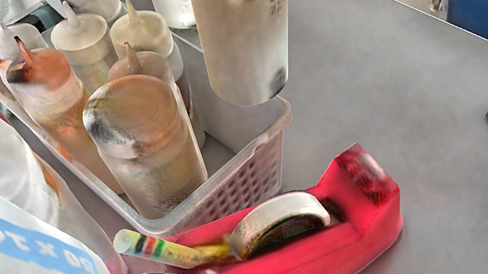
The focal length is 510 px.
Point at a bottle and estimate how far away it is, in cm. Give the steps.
Location: (151, 136)
Edge pixels: (106, 165), (186, 123)
Size in pixels = √((186 − 106)² + (165 − 123)²) = 90 px
True size ≈ 6.5 cm
Distance from the camera = focal length × true size ÷ size in pixels = 510 × 6.5 ÷ 90 = 36.8 cm
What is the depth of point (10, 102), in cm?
44.1
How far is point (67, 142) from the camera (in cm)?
44.3
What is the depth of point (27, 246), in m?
0.252
